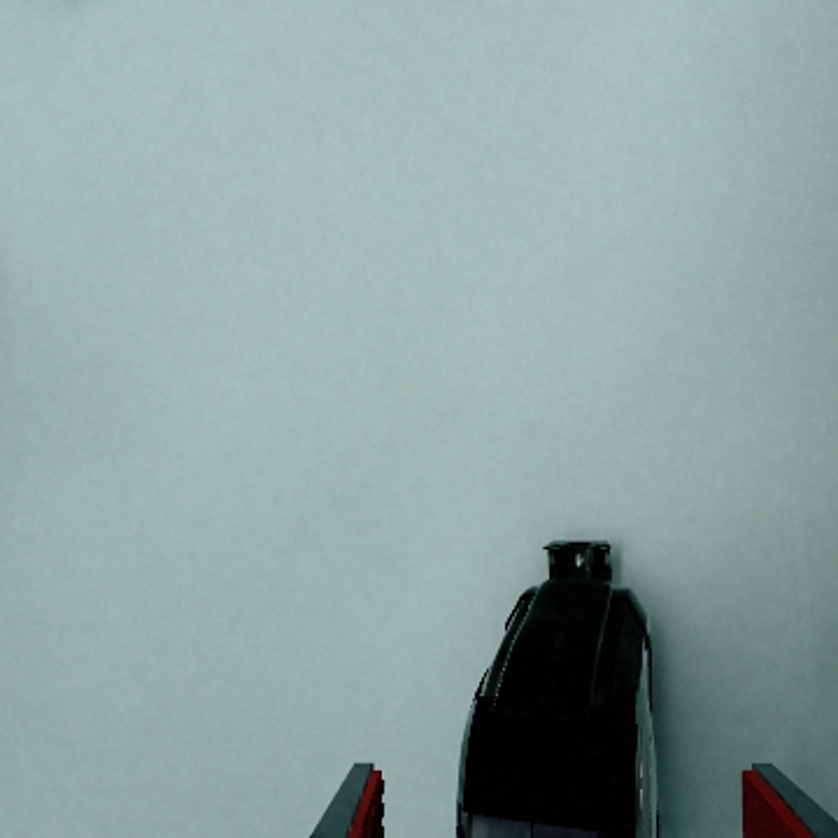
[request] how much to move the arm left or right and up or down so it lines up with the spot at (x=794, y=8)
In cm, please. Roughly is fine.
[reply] right by 8 centimeters and up by 23 centimeters
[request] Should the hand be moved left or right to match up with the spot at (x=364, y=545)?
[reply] left
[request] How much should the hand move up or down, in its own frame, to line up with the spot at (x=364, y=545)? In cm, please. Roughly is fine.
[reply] up by 5 centimeters
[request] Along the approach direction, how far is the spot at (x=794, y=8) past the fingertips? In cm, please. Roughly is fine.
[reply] around 3 centimeters
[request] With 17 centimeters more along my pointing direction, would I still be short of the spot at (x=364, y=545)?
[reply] no
